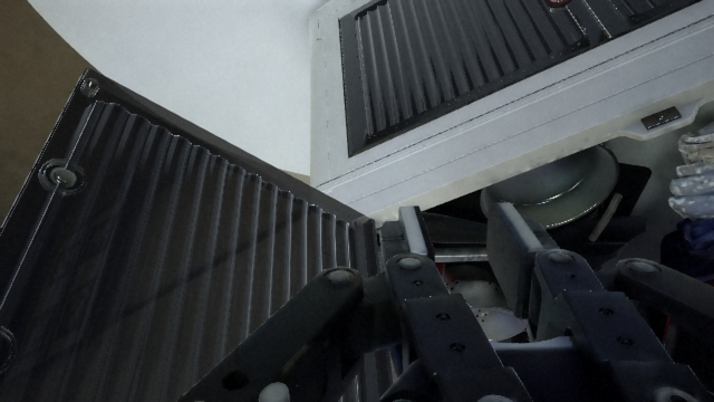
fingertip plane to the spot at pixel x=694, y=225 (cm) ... 12.6
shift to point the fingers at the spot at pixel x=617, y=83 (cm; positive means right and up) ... [12.7, 3.1]
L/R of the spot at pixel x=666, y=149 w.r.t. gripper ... right
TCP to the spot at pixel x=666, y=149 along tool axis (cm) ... 19.0
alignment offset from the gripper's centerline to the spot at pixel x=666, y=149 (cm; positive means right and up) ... [19.7, -2.3]
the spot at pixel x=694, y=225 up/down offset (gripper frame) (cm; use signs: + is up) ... -5.5
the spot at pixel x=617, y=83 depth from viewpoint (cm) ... 29.6
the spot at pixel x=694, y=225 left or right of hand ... right
